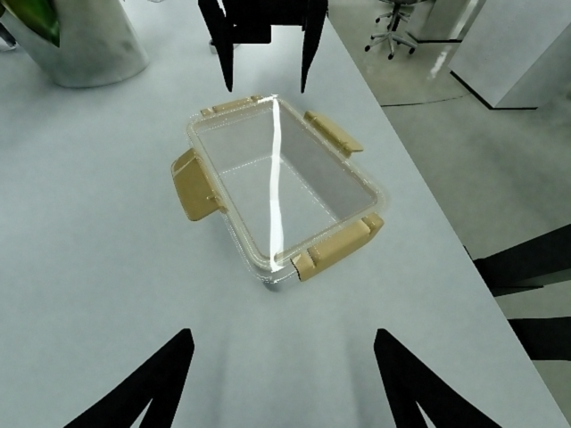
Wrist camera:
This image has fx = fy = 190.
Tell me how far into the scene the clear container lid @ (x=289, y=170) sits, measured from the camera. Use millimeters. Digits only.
146
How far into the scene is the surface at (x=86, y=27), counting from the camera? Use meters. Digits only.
0.315
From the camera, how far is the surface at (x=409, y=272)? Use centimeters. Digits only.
18.1
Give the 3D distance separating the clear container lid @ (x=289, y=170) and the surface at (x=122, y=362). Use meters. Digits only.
0.189
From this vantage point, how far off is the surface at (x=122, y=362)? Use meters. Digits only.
0.144
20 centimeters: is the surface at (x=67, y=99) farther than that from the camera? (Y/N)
Y
